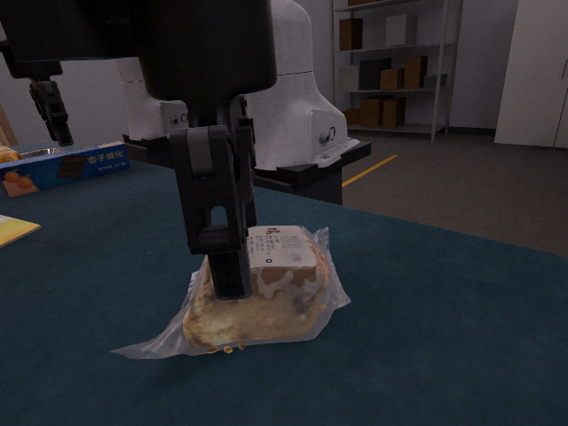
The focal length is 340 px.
The extra depth of the blue long box at [92, 156] over the wrapped pastry packet at [285, 285] is 42 cm.
The distance between the camera and the spot at [272, 131] comes out to 53 cm.
The distance between the lens and the spot at [274, 240] is 25 cm.
Between the spot at [163, 152] and the spot at [266, 12], the lens is nearest to the spot at [266, 12].
Along the optical axis, the spot at [278, 179] lies beyond the spot at [31, 38] by 40 cm.
The distance between the camera and the spot at [198, 230] comes out to 16 cm.
The distance from the blue long box at [92, 156] to the wrapped pastry packet at [285, 285] is 57 cm.
